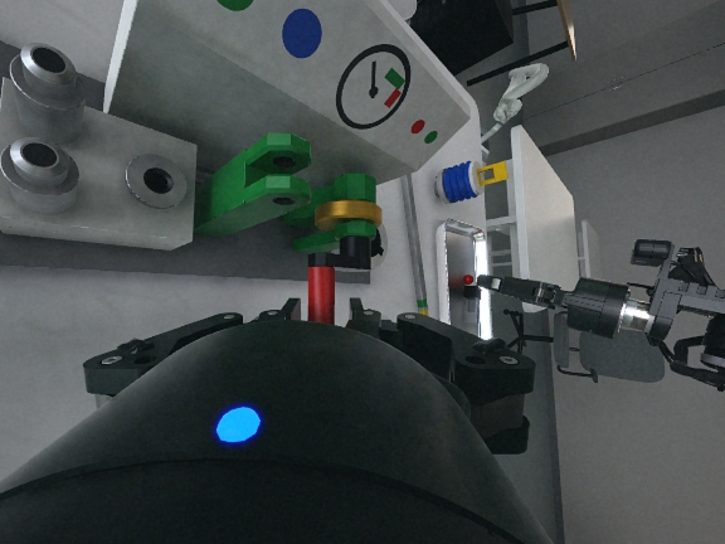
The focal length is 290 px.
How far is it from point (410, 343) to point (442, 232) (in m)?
0.357

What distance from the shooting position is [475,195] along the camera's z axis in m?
0.448

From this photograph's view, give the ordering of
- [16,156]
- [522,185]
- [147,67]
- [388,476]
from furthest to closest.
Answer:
[522,185] > [147,67] > [16,156] > [388,476]

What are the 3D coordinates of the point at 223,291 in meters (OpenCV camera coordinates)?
(-0.106, 0.015, 0.206)

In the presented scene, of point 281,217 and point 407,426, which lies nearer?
point 407,426

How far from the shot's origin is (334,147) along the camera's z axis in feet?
0.568

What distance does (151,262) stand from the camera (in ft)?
0.537

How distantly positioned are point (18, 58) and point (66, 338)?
130 mm

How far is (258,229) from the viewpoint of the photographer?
22.0 centimetres

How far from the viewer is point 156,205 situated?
0.426 feet

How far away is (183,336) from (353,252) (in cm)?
11.2

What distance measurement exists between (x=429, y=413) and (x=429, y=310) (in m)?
0.421

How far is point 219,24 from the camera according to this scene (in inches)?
3.77

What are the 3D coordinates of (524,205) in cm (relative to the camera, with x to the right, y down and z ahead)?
(48.8, -20.3, 93.0)

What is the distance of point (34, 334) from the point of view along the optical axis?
5.16 inches

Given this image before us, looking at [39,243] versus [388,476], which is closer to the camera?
[388,476]

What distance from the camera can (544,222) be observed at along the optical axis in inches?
45.08
